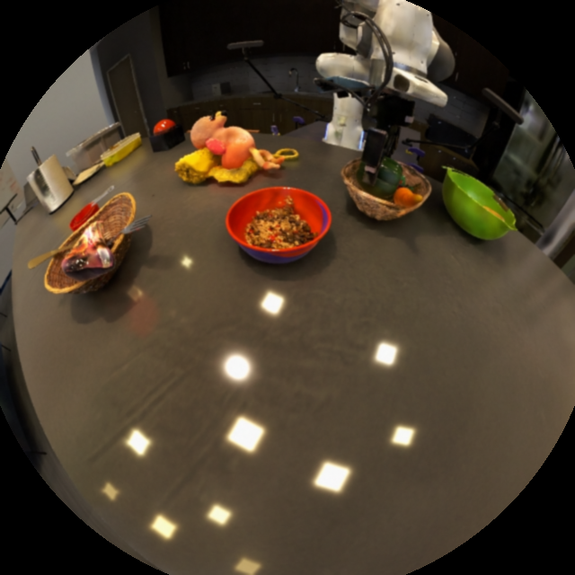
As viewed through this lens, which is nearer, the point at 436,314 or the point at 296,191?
the point at 436,314

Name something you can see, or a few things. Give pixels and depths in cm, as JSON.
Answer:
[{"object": "plush toy", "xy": [216, 134], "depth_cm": 37.1}, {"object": "yellow plastic container", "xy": [118, 152], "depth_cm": 58.3}, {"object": "green bowl", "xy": [472, 218], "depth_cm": 28.0}]

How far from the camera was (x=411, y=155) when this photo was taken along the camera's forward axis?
754 millimetres

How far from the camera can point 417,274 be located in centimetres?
27.5

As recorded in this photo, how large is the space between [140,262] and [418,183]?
0.548 meters

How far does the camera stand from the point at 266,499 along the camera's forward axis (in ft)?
0.431

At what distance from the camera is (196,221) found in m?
0.337

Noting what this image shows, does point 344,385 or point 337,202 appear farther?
point 337,202

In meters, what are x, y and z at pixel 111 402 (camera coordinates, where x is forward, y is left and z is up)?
(0.170, 0.213, -0.140)

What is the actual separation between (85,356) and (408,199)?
0.503 m

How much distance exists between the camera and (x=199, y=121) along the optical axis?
0.346m

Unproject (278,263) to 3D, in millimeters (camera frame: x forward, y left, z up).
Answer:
(283, 11, 32)

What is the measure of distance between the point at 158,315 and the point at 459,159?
2.336 metres

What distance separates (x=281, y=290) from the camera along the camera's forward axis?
26.0 cm

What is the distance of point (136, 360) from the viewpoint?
0.669 ft

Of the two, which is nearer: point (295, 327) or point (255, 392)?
point (255, 392)

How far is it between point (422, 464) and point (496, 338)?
0.223m

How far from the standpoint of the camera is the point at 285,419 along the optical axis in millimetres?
180
